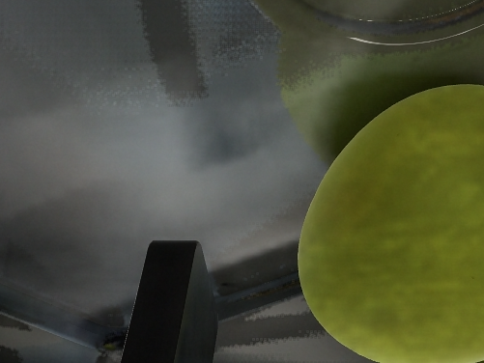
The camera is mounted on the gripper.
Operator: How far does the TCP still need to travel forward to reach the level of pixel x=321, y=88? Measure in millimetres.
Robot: 10mm
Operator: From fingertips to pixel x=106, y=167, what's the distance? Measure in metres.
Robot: 0.052m
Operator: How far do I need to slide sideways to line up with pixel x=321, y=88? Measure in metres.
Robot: 0.016m left
